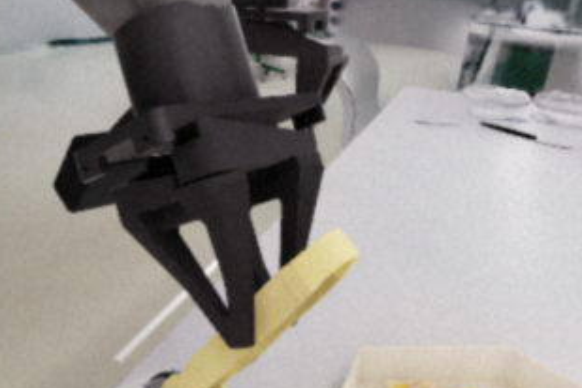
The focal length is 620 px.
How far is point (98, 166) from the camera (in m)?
0.256
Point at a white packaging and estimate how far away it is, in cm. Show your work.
Position in the image: (490, 91)
Edges: (461, 90), (530, 101)
Span in pixels = √((530 − 461)² + (101 − 90)²) = 70 px
Actual span ≈ 17.5 cm
Depth = focal length × actual span / span in pixels = 620 × 17.5 / 70 = 155.0 cm
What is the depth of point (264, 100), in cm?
26.5
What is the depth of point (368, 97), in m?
1.595
